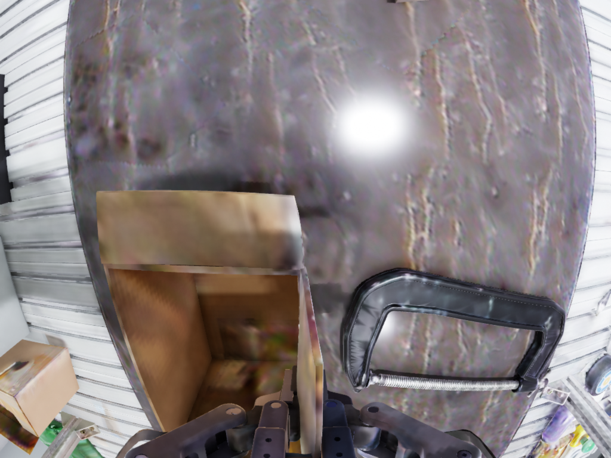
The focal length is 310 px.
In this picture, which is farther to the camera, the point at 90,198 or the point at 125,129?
the point at 90,198

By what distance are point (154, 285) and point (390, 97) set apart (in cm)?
23.4

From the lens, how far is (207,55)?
23.6 centimetres

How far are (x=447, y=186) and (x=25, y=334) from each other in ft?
2.06

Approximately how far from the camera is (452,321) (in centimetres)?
29.7

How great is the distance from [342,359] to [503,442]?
1.264ft

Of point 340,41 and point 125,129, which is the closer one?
point 340,41

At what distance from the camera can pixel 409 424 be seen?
0.343 ft

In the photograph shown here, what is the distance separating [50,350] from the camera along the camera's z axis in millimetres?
334

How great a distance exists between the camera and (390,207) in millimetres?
267

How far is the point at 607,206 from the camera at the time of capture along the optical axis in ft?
0.84

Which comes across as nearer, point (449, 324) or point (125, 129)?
point (125, 129)

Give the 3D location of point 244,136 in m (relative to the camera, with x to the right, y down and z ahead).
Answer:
(-0.053, -0.081, 0.255)

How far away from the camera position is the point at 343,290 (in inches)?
11.45

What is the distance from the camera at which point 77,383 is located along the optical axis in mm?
366

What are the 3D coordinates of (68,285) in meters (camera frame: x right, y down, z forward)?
(-0.308, 0.073, 0.314)

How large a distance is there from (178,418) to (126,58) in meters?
0.32
